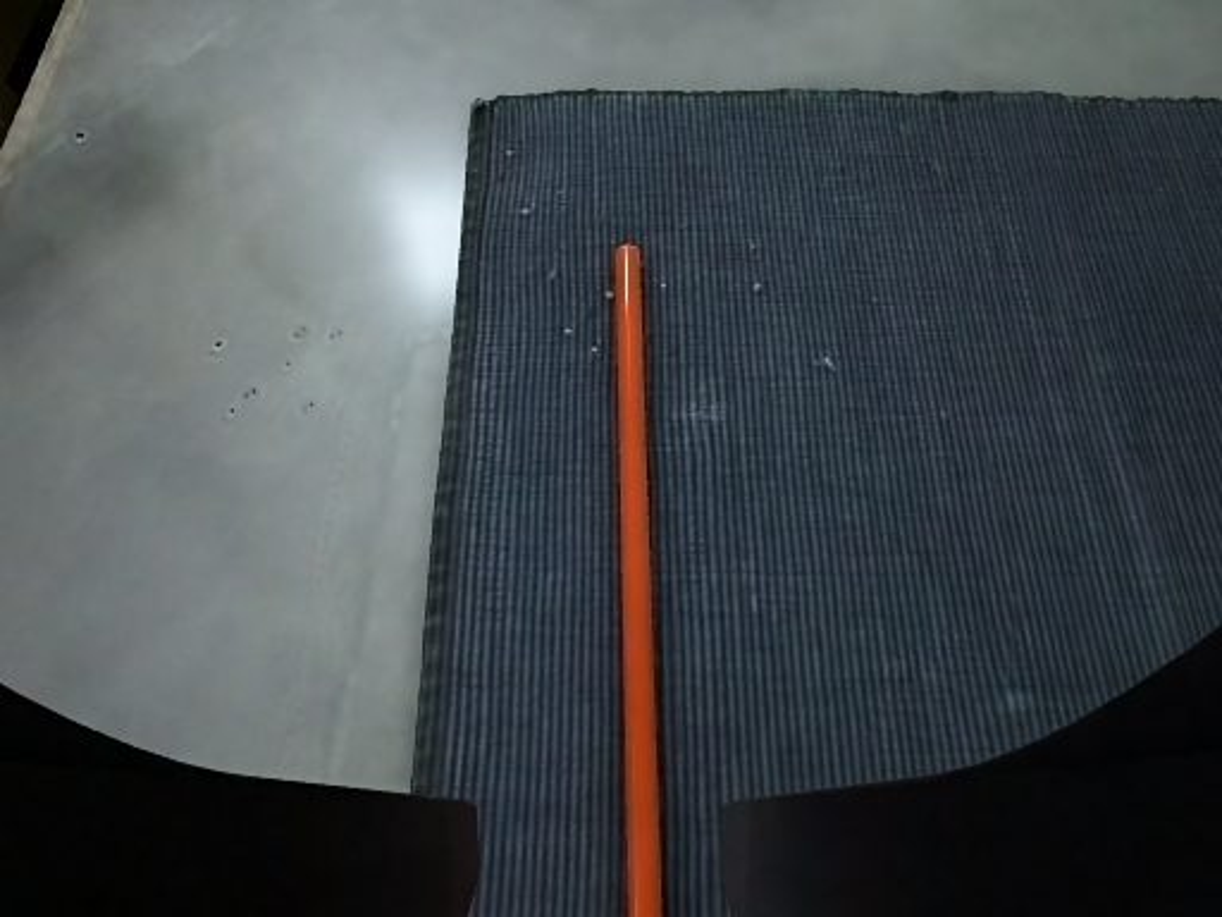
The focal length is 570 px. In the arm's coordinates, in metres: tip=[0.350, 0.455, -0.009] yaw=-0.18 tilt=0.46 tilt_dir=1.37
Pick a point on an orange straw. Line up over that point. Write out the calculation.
Orange straw: at (636, 724)
Spot straight below the gripper: (603, 737)
Gap right in the picture ≈ 0.009 m
Gap up in the picture ≈ 0.005 m
Picture right, in the arm's axes = (cos(yaw), sin(yaw)) = (cos(-0.18), sin(-0.18)) = (0.984, -0.179)
Picture up, in the arm's axes = (-sin(yaw), cos(yaw)) = (0.179, 0.984)
Move = gap right × picture right + gap up × picture up = 0.009 × (0.984, -0.179) + 0.005 × (0.179, 0.984) = (0.010, 0.003) m
Target = tip + move = (0.350, 0.455) + (0.010, 0.003) = (0.360, 0.458) m
Length of the move = √(0.010² + 0.003²) = 0.010 m
Lined up already (within 0.02 m)? 0.010 < 0.02, so yes
